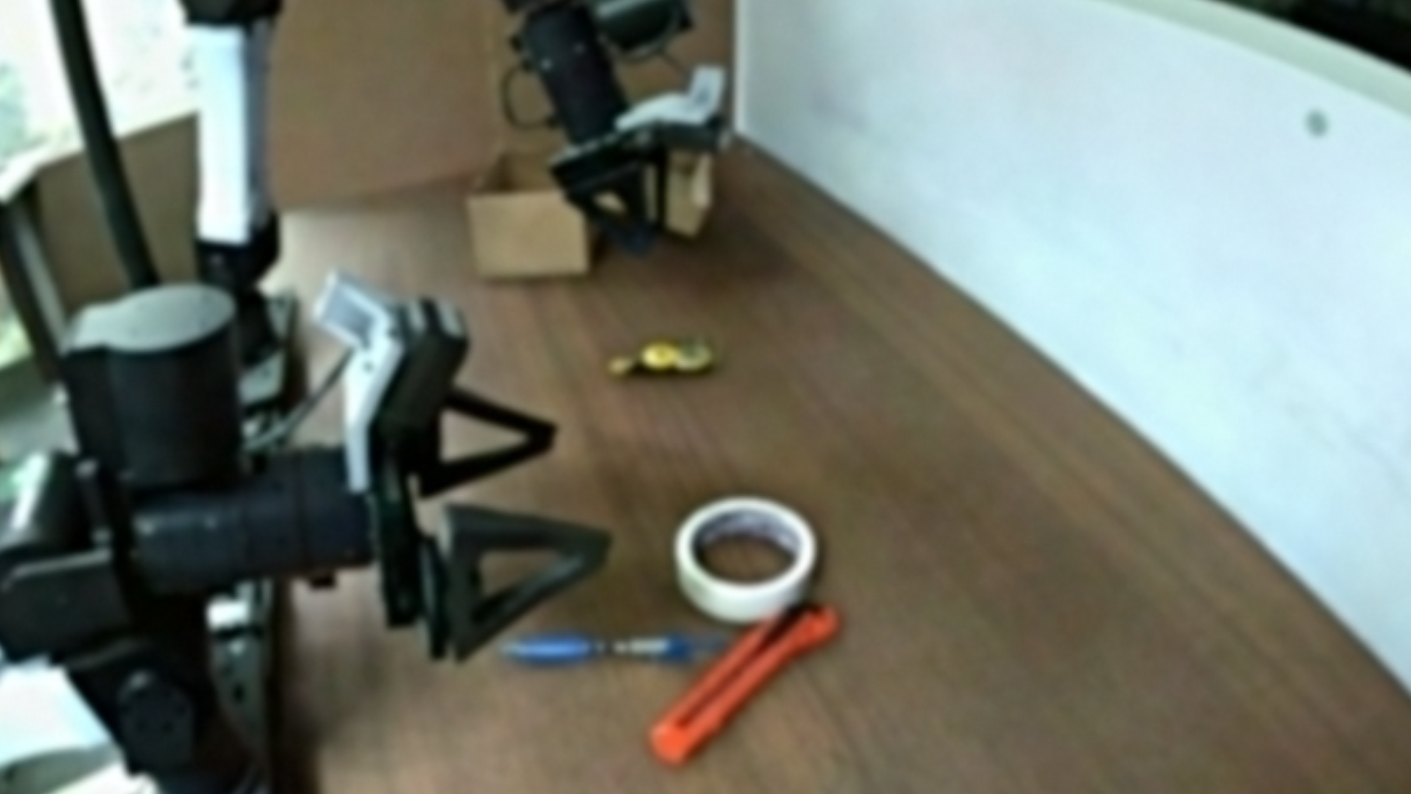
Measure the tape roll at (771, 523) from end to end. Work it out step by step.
Physical size: about 8.8 cm
Endpoints: (678, 560), (811, 560)
Size in the image = 811 - 678 = 133 px
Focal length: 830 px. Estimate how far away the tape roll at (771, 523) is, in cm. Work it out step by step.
Depth = focal length * physical size / size in the image = 830 * 8.8 / 133 = 54.9 cm
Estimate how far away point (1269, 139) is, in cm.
50.1
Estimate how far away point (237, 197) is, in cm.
59.5
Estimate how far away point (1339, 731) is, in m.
0.465
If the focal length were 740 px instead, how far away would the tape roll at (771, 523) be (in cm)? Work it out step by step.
Depth = focal length * physical size / size in the image = 740 * 8.8 / 133 = 49.0 cm
